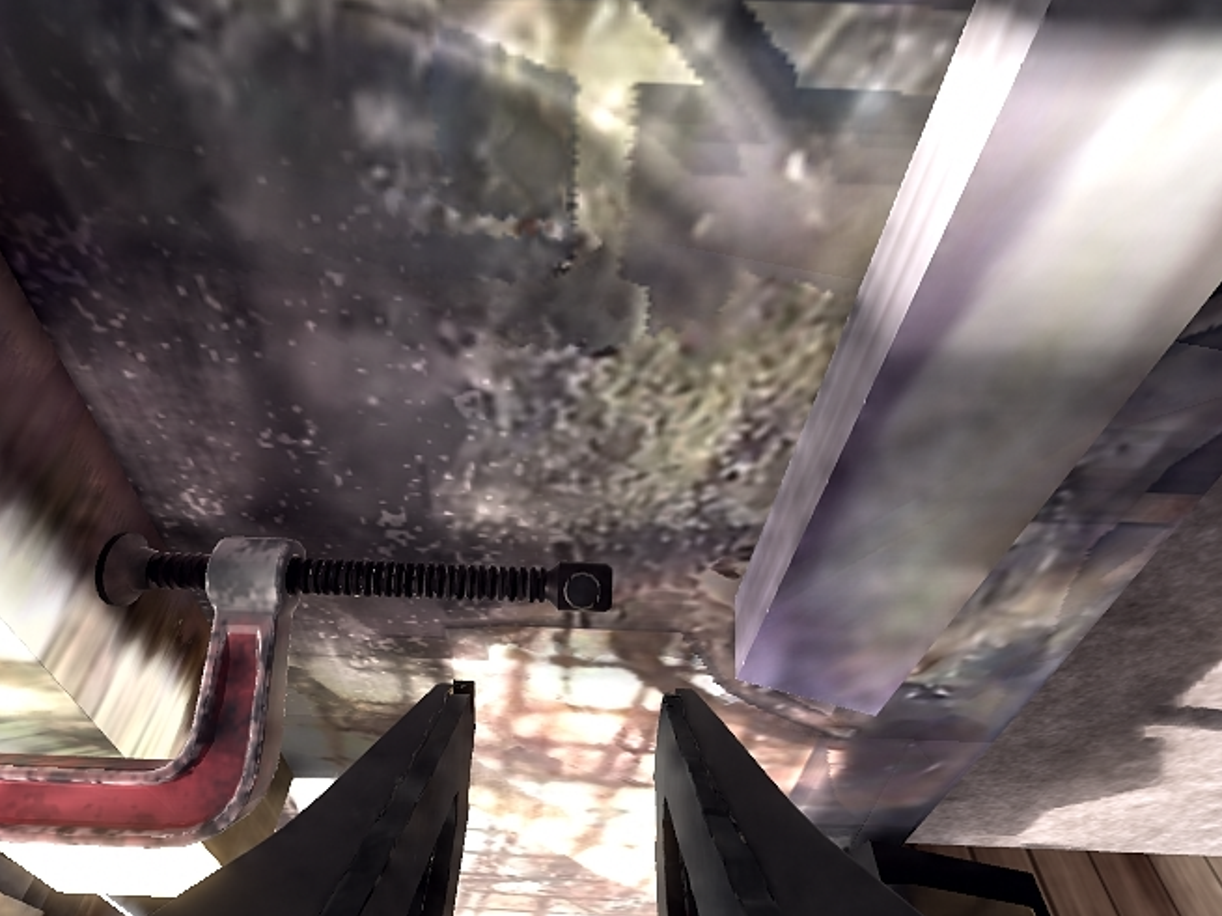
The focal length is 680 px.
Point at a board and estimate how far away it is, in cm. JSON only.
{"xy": [1036, 226], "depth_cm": 9.7}
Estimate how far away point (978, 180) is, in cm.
9.3
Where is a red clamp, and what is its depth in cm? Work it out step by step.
Location: (137, 814)
Opposite edges: (230, 826), (242, 537)
Apparent size = sqrt((242 - 230)^2 + (826 - 537)^2) = 289 px
Real size ≈ 6.3 cm
Depth = focal length * real size / apparent size = 680 * 6.3 / 289 = 14.8 cm
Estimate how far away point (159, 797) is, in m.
0.154
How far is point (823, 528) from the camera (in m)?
0.140
